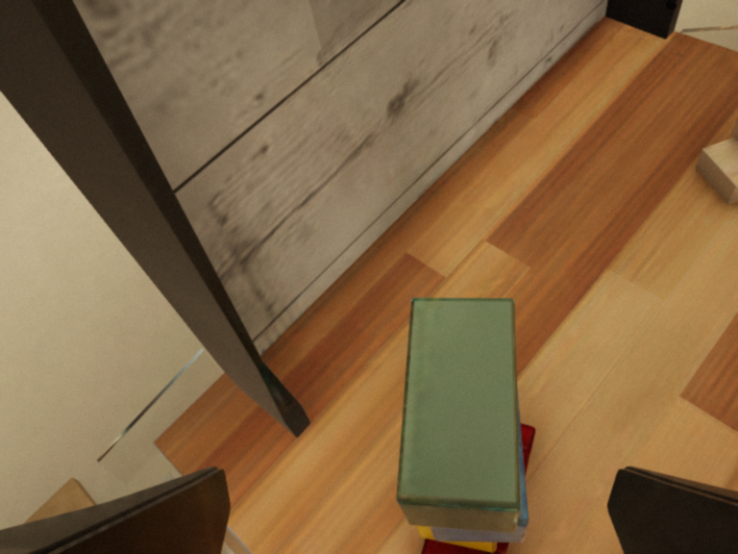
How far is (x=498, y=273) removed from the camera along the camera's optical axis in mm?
323

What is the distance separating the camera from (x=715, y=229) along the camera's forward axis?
0.32m

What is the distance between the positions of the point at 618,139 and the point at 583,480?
198mm

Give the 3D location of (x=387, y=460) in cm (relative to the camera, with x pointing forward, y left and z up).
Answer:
(28.0, -0.8, -8.2)

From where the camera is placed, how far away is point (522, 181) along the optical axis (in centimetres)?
35.3

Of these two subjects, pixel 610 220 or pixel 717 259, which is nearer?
pixel 717 259

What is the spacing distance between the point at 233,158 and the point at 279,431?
0.13 meters

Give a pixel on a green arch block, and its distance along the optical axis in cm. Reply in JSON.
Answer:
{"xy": [452, 371], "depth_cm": 17.3}

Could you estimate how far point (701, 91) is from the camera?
0.37 meters

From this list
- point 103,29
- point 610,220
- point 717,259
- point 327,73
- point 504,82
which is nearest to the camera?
point 103,29

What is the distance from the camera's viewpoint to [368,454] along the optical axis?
0.927ft

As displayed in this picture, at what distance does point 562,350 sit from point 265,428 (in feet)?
0.48

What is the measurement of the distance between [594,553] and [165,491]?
21.2 cm

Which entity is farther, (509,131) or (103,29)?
(509,131)

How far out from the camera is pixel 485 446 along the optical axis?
16.0 centimetres

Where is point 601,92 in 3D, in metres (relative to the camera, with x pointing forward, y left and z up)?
(0.380, -0.142, 0.113)

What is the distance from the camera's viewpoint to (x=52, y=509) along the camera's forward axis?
2.762 feet

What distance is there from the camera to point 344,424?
29.2 cm
